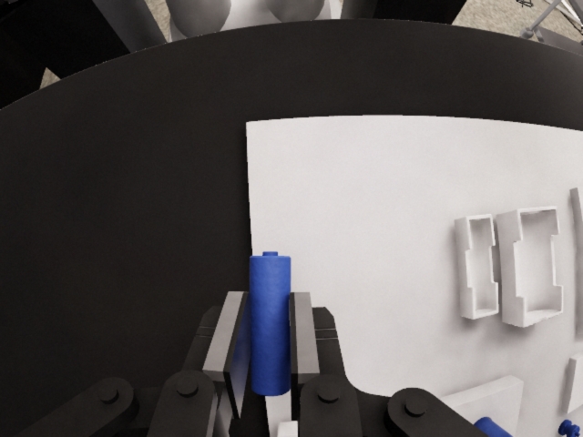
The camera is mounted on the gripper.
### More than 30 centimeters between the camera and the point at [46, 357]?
no

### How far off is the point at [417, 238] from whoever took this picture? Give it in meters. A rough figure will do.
0.15 meters

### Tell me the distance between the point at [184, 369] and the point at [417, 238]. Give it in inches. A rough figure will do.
5 inches

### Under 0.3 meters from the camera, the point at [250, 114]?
yes

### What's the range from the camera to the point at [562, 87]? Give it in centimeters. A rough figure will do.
17 centimeters

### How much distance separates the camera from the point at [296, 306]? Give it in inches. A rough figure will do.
3 inches

